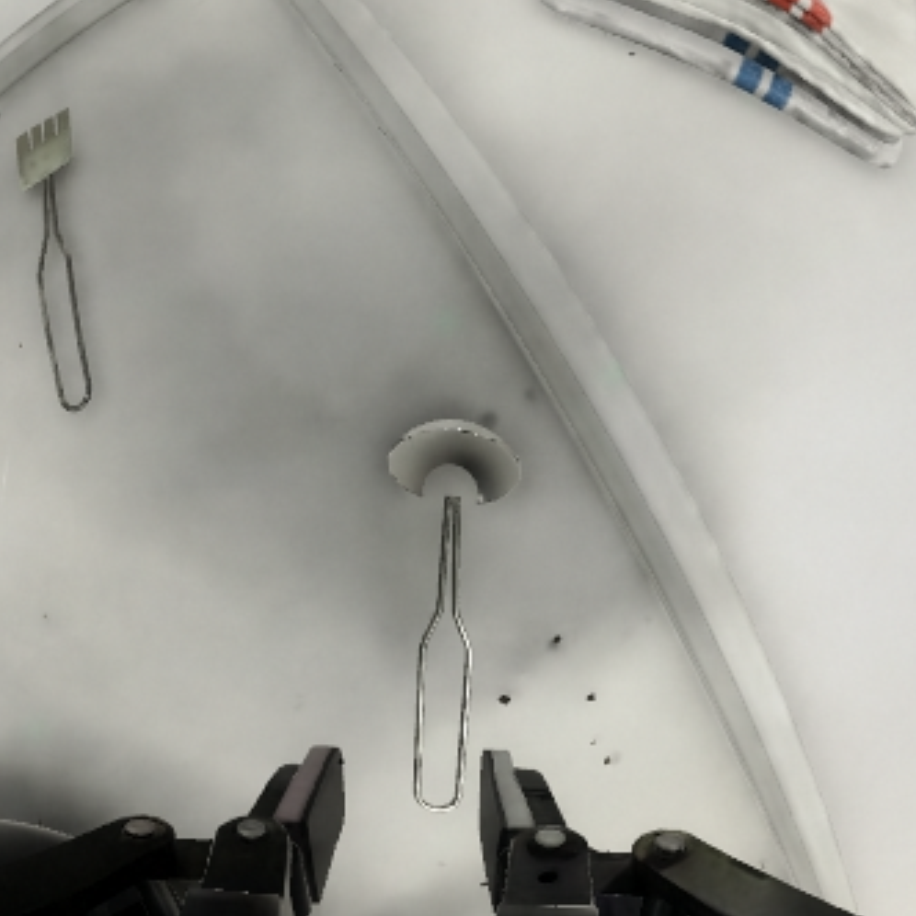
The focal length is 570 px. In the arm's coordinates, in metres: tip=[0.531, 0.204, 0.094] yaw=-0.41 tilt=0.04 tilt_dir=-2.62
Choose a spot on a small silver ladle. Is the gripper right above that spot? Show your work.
Small silver ladle: pixel (486, 448)
Spot straight below the gripper: (422, 708)
Offset right in the picture ≈ 0.020 m
Offset up in the picture ≈ 0.083 m
Picture right, in the arm's axes = (cos(yaw), sin(yaw)) = (cos(-0.41), sin(-0.41)) = (0.917, -0.399)
Picture up, in the arm's axes = (-sin(yaw), cos(yaw)) = (0.399, 0.917)
Move = offset right × picture right + offset up × picture up = 0.020 × (0.917, -0.399) + 0.083 × (0.399, 0.917) = (0.051, 0.068) m
New position = tip + move = (0.531, 0.204) + (0.051, 0.068) = (0.582, 0.272) m
Distance to move = √(0.051² + 0.068²) = 0.085 m
Lined up (within 0.02 m)? 0.085 ≥ 0.02, so no
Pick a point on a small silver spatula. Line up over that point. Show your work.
Small silver spatula: pixel (42, 169)
Spot straight below the gripper: (422, 708)
Offset right in the picture ≈ -0.160 m
Offset up in the picture ≈ 0.199 m
Picture right, in the arm's axes = (cos(yaw), sin(yaw)) = (cos(-0.41), sin(-0.41)) = (0.917, -0.399)
Picture up, in the arm's axes = (-sin(yaw), cos(yaw)) = (0.399, 0.917)
Move = offset right × picture right + offset up × picture up = -0.160 × (0.917, -0.399) + 0.199 × (0.399, 0.917) = (-0.067, 0.246) m
New position = tip + move = (0.531, 0.204) + (-0.067, 0.246) = (0.464, 0.450) m
Distance to move = √((-0.067)² + 0.246²) = 0.255 m
Lined up before moving (within 0.02 m)? 0.255 ≥ 0.02, so no
